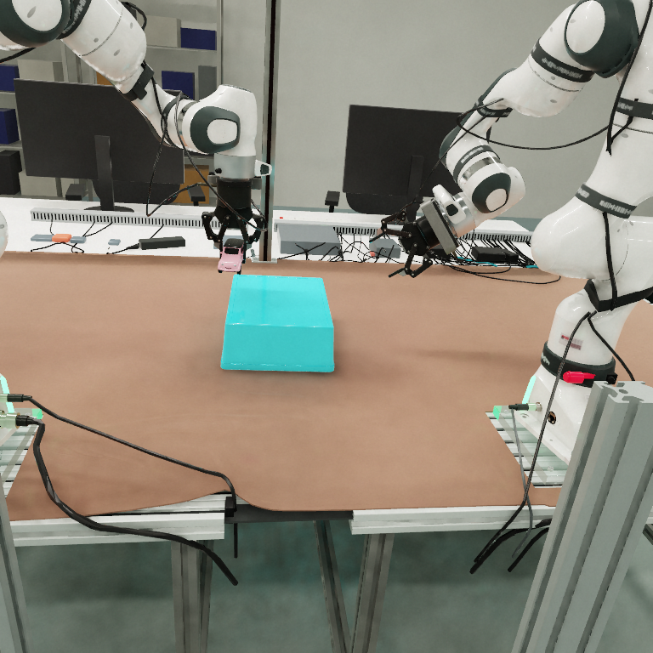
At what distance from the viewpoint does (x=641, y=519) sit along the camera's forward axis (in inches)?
23.83

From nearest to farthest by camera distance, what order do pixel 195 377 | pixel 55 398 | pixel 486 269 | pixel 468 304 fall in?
1. pixel 55 398
2. pixel 195 377
3. pixel 468 304
4. pixel 486 269

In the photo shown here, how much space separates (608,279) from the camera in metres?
0.972

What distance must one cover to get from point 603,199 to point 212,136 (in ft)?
2.308

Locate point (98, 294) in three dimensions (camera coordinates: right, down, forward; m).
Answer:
(-0.613, -0.086, 1.567)

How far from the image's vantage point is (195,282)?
5.584 ft

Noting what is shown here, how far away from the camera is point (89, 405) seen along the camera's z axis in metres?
1.085

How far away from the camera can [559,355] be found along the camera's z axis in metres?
1.028

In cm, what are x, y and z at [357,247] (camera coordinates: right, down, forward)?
(11.7, -30.0, 220.0)

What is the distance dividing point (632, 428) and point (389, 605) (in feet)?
4.168

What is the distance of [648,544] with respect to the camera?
6.282ft

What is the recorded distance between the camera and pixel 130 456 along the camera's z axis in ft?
3.155

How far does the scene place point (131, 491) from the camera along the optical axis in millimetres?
883

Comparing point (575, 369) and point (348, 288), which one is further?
point (348, 288)

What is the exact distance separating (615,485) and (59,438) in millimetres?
847

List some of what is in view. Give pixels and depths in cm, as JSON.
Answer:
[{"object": "cyan plastic bin", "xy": [275, 309], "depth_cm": 129.8}]

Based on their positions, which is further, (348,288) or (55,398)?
(348,288)

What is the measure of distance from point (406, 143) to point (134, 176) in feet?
3.625
